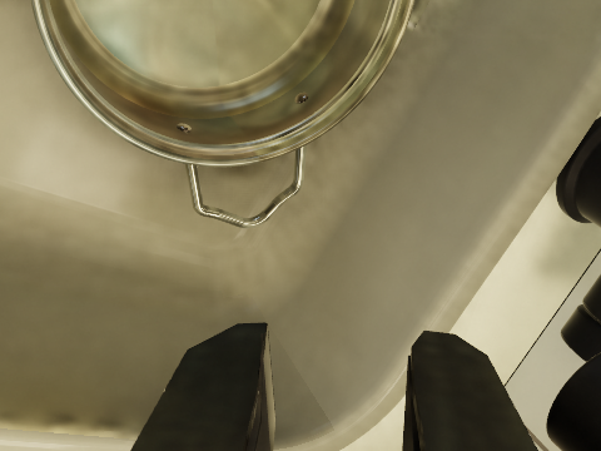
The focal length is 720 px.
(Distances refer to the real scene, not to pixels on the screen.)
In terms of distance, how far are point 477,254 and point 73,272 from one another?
11.9cm

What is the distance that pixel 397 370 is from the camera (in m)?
0.21

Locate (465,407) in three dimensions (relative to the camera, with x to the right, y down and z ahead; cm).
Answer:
(2.2, 2.4, 9.4)

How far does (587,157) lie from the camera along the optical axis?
20.2 centimetres

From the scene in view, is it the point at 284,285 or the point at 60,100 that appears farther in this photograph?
the point at 284,285

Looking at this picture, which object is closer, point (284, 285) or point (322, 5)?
point (322, 5)

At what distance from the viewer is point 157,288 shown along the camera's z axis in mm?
235

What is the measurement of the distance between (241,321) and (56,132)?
0.09m

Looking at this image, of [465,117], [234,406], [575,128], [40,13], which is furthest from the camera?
[465,117]

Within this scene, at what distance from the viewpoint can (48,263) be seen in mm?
214

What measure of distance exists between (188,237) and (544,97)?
0.12m

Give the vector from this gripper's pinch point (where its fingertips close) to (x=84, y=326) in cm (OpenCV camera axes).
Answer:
(-6.6, 0.4, 8.8)

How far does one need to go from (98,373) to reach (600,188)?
0.479 ft

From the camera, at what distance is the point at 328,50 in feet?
0.72

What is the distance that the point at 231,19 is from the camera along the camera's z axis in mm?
208

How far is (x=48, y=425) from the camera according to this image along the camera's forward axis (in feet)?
0.55

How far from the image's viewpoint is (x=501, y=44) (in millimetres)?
211

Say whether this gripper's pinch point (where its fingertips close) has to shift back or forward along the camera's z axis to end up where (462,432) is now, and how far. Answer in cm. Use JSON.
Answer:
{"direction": "back", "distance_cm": 2.7}

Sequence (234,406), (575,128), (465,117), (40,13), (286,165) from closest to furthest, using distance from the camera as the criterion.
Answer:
(234,406) < (40,13) < (575,128) < (465,117) < (286,165)

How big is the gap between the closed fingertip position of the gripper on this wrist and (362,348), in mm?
108

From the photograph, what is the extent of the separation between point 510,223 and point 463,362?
0.354 feet

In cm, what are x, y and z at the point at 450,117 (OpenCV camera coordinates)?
(4.6, -3.3, 22.0)

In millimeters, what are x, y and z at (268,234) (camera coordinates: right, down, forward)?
(-11, 3, 253)

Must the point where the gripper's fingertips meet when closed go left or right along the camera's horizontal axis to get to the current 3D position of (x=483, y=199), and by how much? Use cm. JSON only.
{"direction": "right", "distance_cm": 4.7}

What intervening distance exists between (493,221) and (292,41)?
0.08 meters

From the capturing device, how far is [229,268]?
0.25 meters
